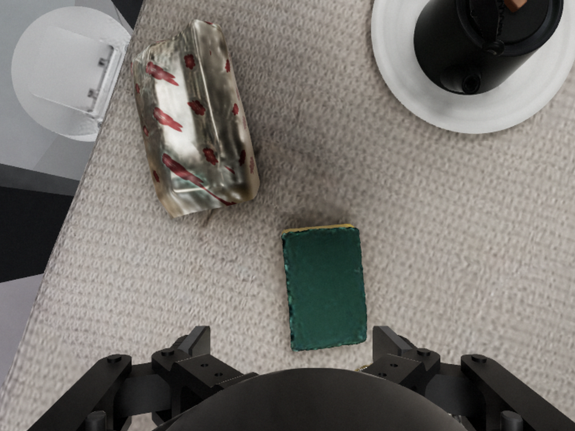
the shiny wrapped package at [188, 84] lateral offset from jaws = Left 0.076 meters.
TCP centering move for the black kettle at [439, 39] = Right 0.118 meters, up 0.207 meters.
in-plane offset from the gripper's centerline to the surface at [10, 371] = Left 0.243 meters, down 0.066 meters.
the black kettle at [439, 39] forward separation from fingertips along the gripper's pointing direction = 0.081 meters.
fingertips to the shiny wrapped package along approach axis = 0.076 meters.
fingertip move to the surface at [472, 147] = Right 0.166 meters, up 0.132 meters, forward 0.118 meters.
